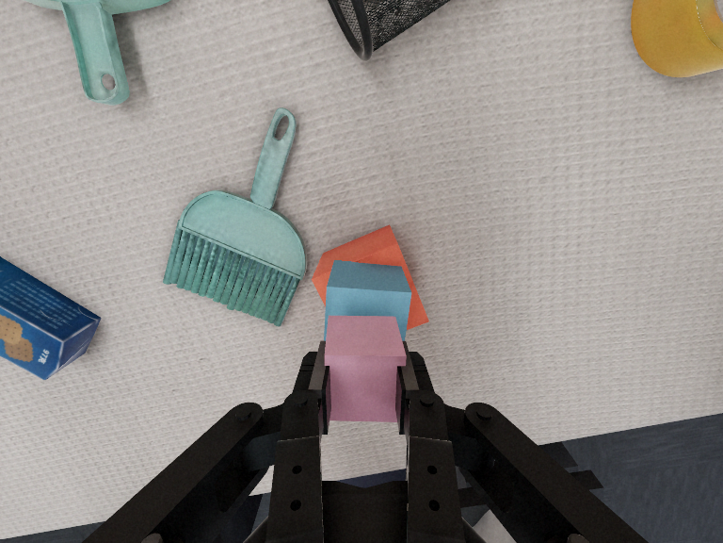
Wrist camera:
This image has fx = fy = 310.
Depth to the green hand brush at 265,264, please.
I'd estimate 29.4 centimeters.

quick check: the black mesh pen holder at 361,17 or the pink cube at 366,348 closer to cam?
The closer one is the pink cube.

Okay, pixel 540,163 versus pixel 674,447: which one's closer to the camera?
Pixel 540,163 is closer to the camera.

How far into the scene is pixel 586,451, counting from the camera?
Somewhere near 133.0 centimeters.

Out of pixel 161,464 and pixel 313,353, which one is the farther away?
Pixel 161,464 lies farther out.

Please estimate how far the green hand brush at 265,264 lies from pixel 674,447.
Just about 189.5 centimeters.

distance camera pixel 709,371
I'd estimate 34.3 centimeters.

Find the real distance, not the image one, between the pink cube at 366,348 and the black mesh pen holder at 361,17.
My estimate is 18.1 centimeters.

